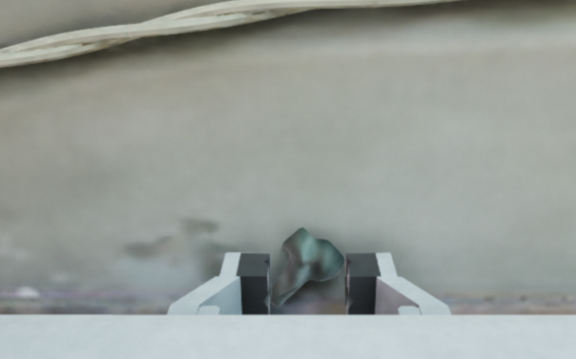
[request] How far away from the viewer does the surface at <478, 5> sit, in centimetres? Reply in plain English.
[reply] Estimated at 17.1 cm.
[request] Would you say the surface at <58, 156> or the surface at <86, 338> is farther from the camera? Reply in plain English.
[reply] The surface at <58, 156>, I'd say.
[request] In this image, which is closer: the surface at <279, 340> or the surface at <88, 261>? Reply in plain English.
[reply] The surface at <279, 340> is in front.
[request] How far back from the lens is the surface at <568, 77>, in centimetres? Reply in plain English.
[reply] About 17.8 cm from the camera.
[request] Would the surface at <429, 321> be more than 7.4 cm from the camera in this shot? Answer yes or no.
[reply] yes
